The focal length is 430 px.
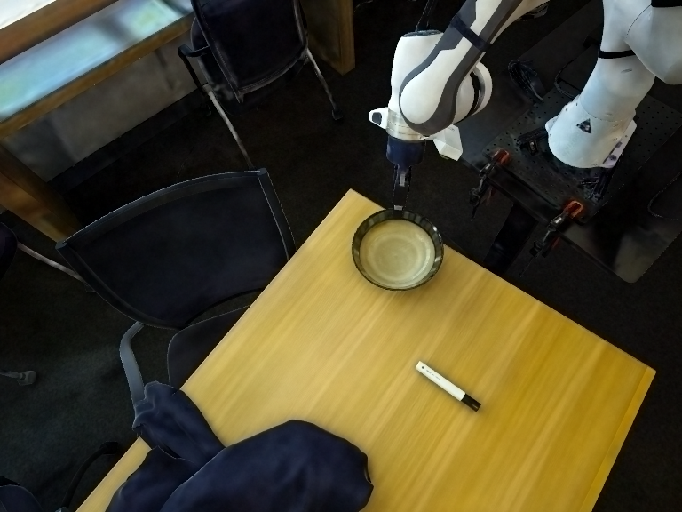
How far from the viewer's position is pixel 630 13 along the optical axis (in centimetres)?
75.4

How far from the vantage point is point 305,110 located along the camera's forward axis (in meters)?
2.18

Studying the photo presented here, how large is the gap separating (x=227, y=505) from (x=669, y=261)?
6.030 feet

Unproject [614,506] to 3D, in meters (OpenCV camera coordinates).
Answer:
(0.881, 0.804, 1.399)

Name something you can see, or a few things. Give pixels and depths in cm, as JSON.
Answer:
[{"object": "white marker", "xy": [433, 376], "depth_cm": 87.7}, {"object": "chair", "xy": [256, 58], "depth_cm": 159.6}, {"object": "bowl", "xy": [408, 245], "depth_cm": 100.6}]

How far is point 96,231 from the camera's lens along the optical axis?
0.88 m

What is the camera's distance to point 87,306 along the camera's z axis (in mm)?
1812

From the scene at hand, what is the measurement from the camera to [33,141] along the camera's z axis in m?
1.81

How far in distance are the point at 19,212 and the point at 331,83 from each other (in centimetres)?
149.7

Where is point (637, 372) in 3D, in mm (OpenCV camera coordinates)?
(594, 232, 873)

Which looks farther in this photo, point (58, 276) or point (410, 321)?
point (58, 276)

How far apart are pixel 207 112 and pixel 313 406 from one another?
69.14 inches

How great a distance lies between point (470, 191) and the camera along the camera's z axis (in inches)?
44.87

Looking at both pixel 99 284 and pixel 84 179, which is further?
pixel 84 179

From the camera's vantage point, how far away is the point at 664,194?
104.7 centimetres

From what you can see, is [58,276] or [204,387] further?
[58,276]

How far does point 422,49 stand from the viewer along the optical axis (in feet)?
2.36

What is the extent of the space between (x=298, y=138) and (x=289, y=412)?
59.75 inches
